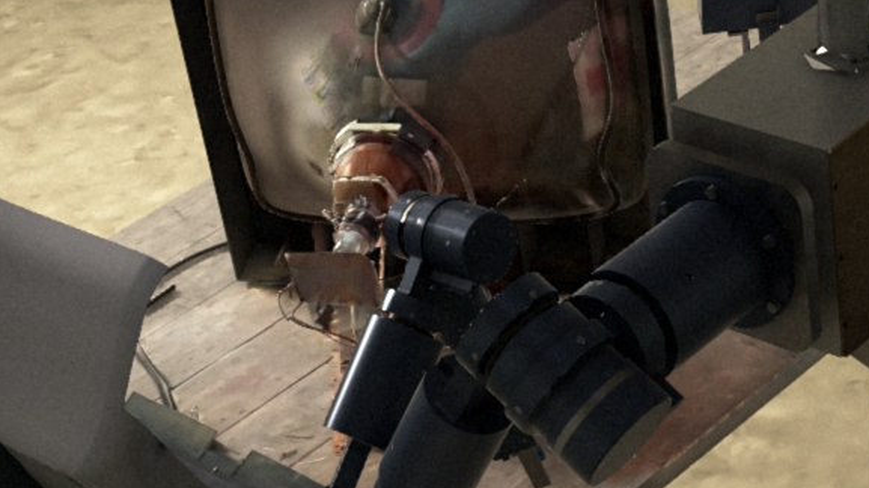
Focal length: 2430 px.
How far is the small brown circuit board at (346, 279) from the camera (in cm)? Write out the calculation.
Physical size ≈ 8.8 cm
Edge pixels: (292, 279), (379, 279)
Size in pixels = 379 - 292 = 87 px
Depth = focal length · physical size / size in pixels = 2430 · 8.8 / 87 = 245.8 cm
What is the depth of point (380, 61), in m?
2.40
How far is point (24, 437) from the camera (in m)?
2.05
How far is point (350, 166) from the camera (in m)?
2.41
